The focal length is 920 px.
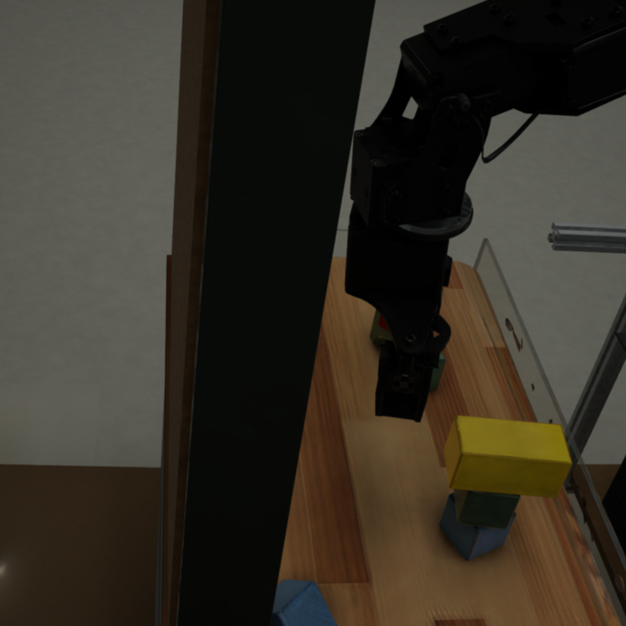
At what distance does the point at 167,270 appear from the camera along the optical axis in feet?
2.31

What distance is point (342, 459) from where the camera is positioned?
1.904ft

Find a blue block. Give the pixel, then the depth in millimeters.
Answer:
[313,622], 478 millimeters

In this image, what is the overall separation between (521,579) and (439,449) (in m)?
0.10

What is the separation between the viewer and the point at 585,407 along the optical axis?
3.365 feet

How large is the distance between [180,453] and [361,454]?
220mm

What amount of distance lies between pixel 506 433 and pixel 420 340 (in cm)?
10.7

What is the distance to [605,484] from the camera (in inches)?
43.18

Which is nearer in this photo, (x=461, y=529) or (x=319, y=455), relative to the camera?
(x=461, y=529)

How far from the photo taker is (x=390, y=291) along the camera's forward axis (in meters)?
0.44

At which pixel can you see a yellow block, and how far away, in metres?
(536, 455), 0.482 metres

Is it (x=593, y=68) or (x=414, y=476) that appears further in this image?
(x=414, y=476)

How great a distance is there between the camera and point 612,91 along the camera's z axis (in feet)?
1.17

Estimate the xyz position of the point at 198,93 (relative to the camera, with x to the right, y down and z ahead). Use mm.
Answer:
(-38, -73, 306)

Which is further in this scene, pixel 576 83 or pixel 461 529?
pixel 461 529

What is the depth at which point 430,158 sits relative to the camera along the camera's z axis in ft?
1.22

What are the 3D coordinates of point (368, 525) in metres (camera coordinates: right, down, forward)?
(0.033, 0.125, 0.543)

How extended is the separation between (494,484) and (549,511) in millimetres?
98

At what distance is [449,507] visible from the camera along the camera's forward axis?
0.53 metres

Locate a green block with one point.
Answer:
(472, 506)
